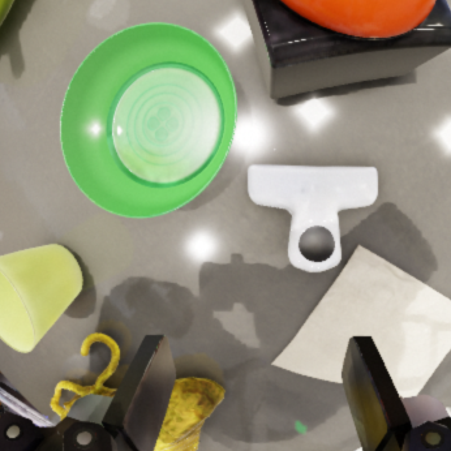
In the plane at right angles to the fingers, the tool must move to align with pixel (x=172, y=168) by 6.2 centimeters left and 5.0 centimeters up.
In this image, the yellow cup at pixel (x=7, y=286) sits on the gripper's left.
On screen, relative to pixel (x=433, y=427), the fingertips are higher.
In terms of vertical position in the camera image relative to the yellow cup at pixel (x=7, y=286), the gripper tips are further down.
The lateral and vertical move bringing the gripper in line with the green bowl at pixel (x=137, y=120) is 9.0 centimeters left and 8.7 centimeters up.
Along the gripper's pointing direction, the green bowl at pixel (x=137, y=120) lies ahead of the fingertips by 12.6 centimeters.
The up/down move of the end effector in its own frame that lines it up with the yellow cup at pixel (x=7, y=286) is 4.0 centimeters down.
